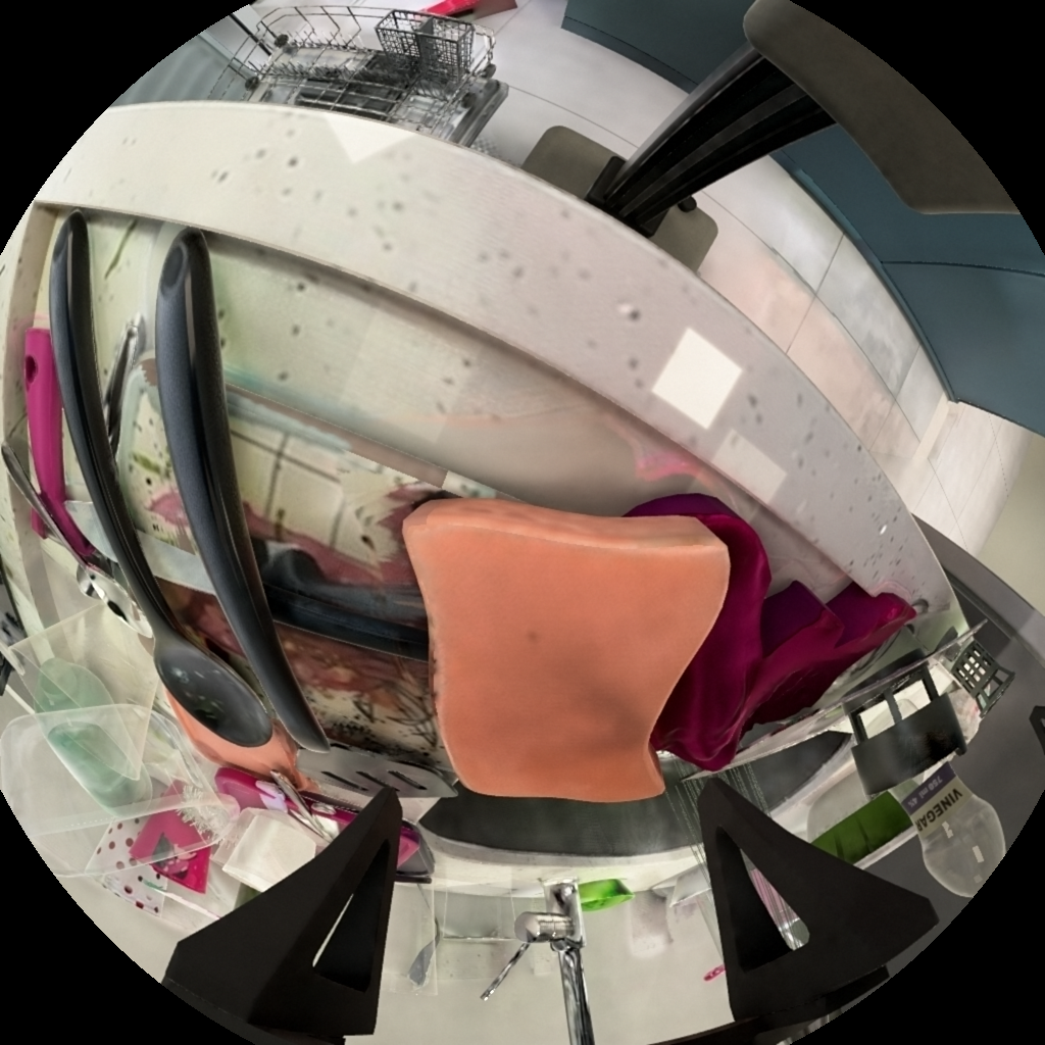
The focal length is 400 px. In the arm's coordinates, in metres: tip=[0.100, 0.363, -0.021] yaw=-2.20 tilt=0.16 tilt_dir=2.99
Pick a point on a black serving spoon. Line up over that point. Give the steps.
Black serving spoon: at (210, 704)
Going straight down, the gripper lands at: (544, 731)
Gap right in the image ≈ -0.170 m
Gap up in the image ≈ -0.041 m, ignoring height (the point only appears above the landing spot because of the viewpoint)
Image right, in the arm's axes = (cos(yaw), sin(yaw)) = (cos(-2.20), sin(-2.20)) = (-0.589, -0.808)
Image up, in the arm's axes = (-sin(yaw), cos(yaw)) = (0.808, -0.589)
Move = gap right × image right + gap up × image up = -0.170 × (-0.589, -0.808) + (-0.041) × (0.808, -0.589) = (0.067, 0.162) m
Target = tip + move = (0.100, 0.363) + (0.067, 0.162) = (0.167, 0.525) m
Length of the move = √(0.067² + 0.162²) = 0.175 m
Lined up already (within 0.02 m)? 0.175 ≥ 0.02, so no
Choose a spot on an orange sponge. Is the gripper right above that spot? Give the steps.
Orange sponge: at (571, 607)
Going straight down, the gripper lands at: (544, 731)
Gap right in the image ≈ 0.006 m
Gap up in the image ≈ 0.046 m
Image right, in the arm's axes = (cos(yaw), sin(yaw)) = (cos(-2.20), sin(-2.20)) = (-0.589, -0.808)
Image up, in the arm's axes = (-sin(yaw), cos(yaw)) = (0.808, -0.589)
Move = gap right × image right + gap up × image up = 0.006 × (-0.589, -0.808) + 0.046 × (0.808, -0.589) = (0.034, -0.032) m
Target = tip + move = (0.100, 0.363) + (0.034, -0.032) = (0.134, 0.331) m
Length of the move = √(0.034² + (-0.032)²) = 0.047 m
Lined up (within 0.02 m)? 0.047 ≥ 0.02, so no
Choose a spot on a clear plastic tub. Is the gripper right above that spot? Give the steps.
Clear plastic tub: at (173, 783)
Going straight down, the gripper lands at: (544, 731)
Gap right in the image ≈ -0.212 m
Gap up in the image ≈ -0.085 m
Image right, in the arm's axes = (cos(yaw), sin(yaw)) = (cos(-2.20), sin(-2.20)) = (-0.589, -0.808)
Image up, in the arm's axes = (-sin(yaw), cos(yaw)) = (0.808, -0.589)
Move = gap right × image right + gap up × image up = -0.212 × (-0.589, -0.808) + (-0.085) × (0.808, -0.589) = (0.056, 0.221) m
Target = tip + move = (0.100, 0.363) + (0.056, 0.221) = (0.156, 0.584) m
Length of the move = √(0.056² + 0.221²) = 0.228 m
Lined up (within 0.02 m)? 0.228 ≥ 0.02, so no
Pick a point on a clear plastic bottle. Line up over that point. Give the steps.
Clear plastic bottle: at (893, 791)
Going straight down, the gripper lands at: (544, 731)
Gap right in the image ≈ 0.353 m
Gap up in the image ≈ -0.213 m
Image right, in the arm's axes = (cos(yaw), sin(yaw)) = (cos(-2.20), sin(-2.20)) = (-0.589, -0.808)
Image up, in the arm's axes = (-sin(yaw), cos(yaw)) = (0.808, -0.589)
Move = gap right × image right + gap up × image up = 0.353 × (-0.589, -0.808) + (-0.213) × (0.808, -0.589) = (-0.380, -0.160) m
Target = tip + move = (0.100, 0.363) + (-0.380, -0.160) = (-0.280, 0.203) m
Length of the move = √((-0.380)² + (-0.160)²) = 0.412 m
Lined up already (within 0.02 m)? 0.412 ≥ 0.02, so no
